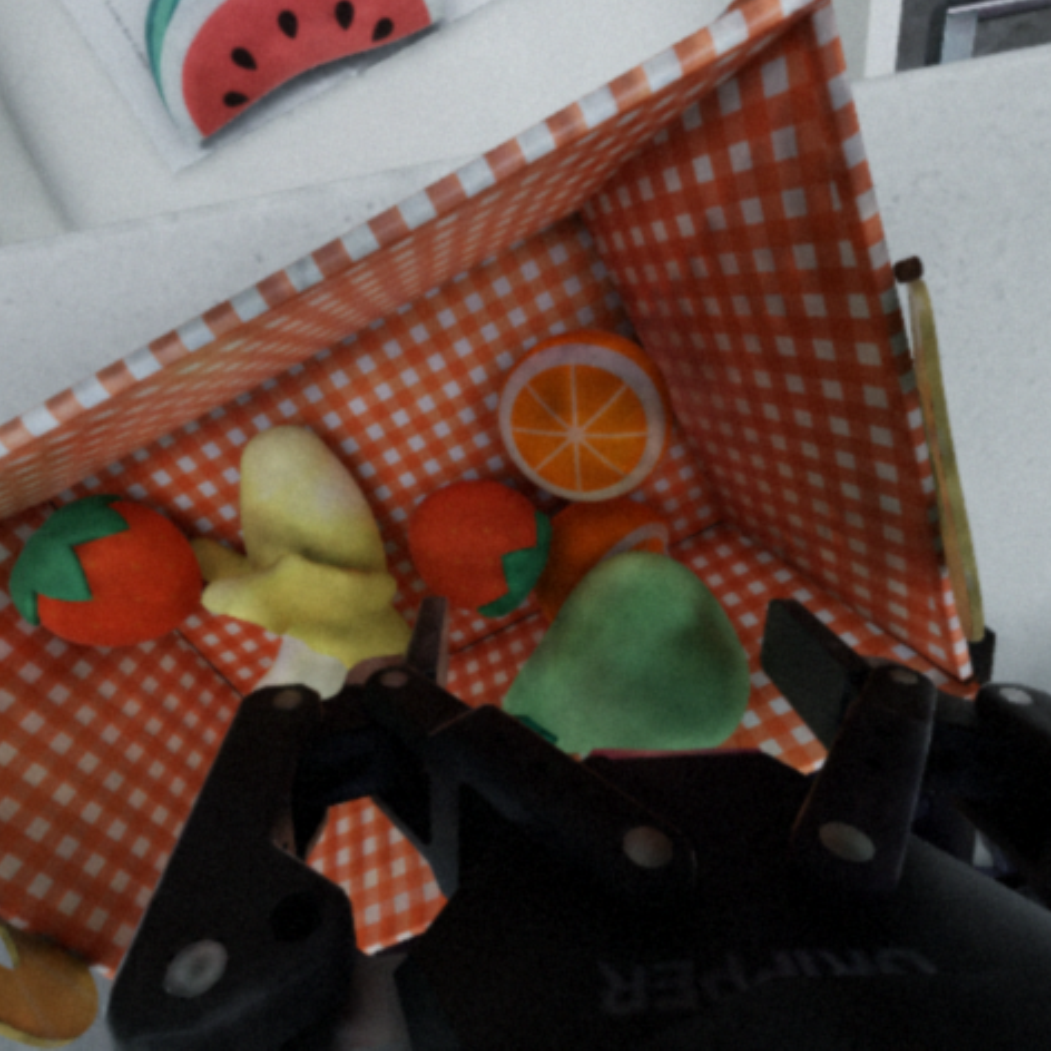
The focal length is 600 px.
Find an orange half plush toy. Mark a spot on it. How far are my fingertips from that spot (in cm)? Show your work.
Where the fingertips would meet: pixel (600, 609), depth ≈ 17.6 cm
Orange half plush toy: pixel (562, 401), depth ≈ 17.8 cm
Forward = object depth - fingertip depth = 17.8 - 17.6 = 0.2 cm
Right of the fingertips ≈ -1.1 cm
Down from the fingertips ≈ -6.1 cm
Straight-line distance = sqrt(forward^2 + right^2 + down^2) = sqrt(0.2^2 + (-1.1)^2 + (-6.1)^2) = 6.2 cm
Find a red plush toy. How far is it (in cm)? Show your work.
Location: (495, 533)
Edge pixels: (418, 504), (536, 582)
Size in pixels = sqrt((536 - 418)^2 + (582 - 504)^2) = 141 px
True size ≈ 4.8 cm
Distance from the camera = focal length * true size / size in pixels = 600 * 4.8 / 141 = 20.4 cm
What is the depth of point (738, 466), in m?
0.21
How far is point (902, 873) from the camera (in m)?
0.08
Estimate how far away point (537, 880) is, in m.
0.08
